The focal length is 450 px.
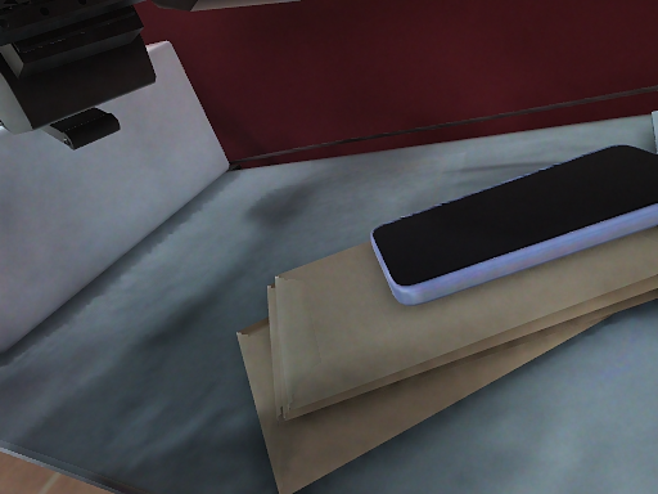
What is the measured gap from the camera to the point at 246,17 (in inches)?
25.13

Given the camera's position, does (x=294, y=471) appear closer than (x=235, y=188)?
Yes

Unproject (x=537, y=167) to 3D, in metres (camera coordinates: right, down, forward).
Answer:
(0.154, -0.058, 0.329)

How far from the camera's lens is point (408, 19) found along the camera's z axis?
0.56 m

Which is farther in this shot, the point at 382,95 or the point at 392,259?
the point at 382,95

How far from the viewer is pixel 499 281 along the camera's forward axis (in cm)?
21.3

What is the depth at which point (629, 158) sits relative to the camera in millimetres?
248

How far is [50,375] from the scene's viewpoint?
0.962ft

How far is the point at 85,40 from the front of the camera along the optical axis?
0.498ft

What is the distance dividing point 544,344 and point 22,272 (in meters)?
0.36

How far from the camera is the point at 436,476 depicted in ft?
0.53

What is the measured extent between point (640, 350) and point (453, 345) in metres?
0.07

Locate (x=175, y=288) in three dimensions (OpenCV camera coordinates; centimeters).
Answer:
(-11.7, 3.2, 34.0)

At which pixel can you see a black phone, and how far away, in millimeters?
[596, 207], 217 millimeters

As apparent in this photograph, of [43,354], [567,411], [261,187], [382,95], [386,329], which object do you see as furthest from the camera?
[382,95]

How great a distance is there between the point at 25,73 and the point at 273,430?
0.16 meters

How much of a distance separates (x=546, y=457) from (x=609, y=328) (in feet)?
0.23

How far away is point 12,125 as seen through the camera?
0.589ft

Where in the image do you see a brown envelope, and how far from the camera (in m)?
[338, 349], 0.208 m
